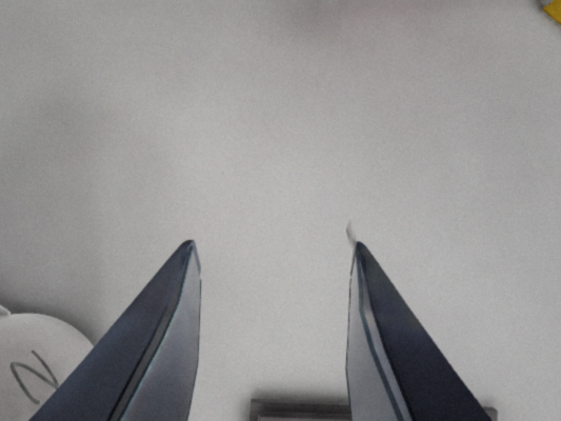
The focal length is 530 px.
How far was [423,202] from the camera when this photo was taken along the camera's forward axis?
0.252m

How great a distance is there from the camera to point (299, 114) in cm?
25.4

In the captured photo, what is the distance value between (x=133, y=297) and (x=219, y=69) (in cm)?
11.4

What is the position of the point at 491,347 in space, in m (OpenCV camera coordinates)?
(0.099, 0.064, 0.247)

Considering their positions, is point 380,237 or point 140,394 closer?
point 140,394

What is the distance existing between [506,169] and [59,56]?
0.219m

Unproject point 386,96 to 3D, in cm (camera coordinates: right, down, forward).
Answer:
(5.1, -5.5, 25.6)

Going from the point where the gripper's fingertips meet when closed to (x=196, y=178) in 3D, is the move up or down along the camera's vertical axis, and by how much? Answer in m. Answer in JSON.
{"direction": "up", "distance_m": 0.026}

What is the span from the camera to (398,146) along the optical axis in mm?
254

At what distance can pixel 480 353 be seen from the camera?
0.811ft

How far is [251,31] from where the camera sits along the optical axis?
0.841 ft

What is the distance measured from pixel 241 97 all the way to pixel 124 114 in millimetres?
55

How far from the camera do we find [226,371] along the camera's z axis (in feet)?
0.799

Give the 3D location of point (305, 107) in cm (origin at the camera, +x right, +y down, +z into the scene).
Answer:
(1.2, -4.9, 25.4)

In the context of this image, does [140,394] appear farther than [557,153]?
No

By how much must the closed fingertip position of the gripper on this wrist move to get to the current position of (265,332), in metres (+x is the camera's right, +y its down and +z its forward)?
(-0.006, 0.045, 0.140)

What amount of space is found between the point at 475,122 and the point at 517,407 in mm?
136

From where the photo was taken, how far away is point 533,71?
0.259 meters

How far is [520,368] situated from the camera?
0.811 feet

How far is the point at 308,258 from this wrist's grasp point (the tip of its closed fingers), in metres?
0.145

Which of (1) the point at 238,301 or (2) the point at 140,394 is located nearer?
(2) the point at 140,394

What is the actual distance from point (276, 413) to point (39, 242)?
0.132 metres

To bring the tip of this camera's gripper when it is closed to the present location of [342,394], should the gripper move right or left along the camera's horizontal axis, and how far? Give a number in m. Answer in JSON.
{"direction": "right", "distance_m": 0.029}

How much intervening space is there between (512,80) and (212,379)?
0.202 m

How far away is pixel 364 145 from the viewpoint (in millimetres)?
253
